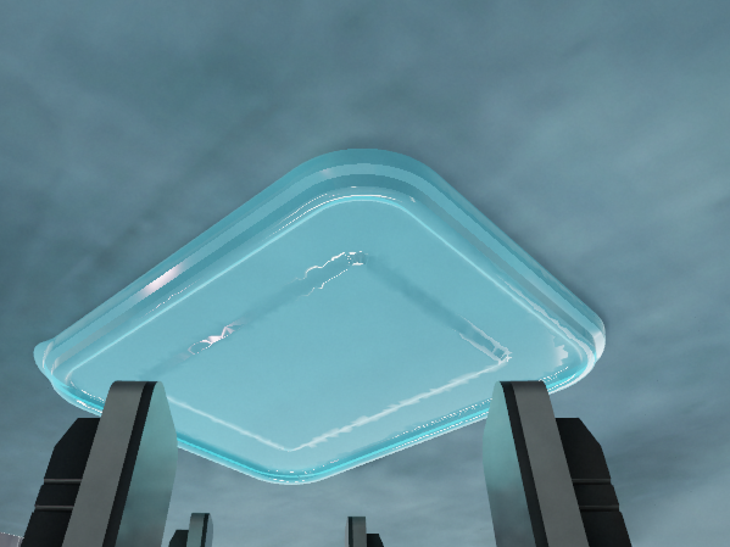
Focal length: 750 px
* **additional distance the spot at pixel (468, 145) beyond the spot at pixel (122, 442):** 60mm
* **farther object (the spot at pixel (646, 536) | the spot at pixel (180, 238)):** the spot at pixel (646, 536)
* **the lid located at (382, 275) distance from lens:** 186mm
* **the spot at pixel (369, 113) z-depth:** 156mm
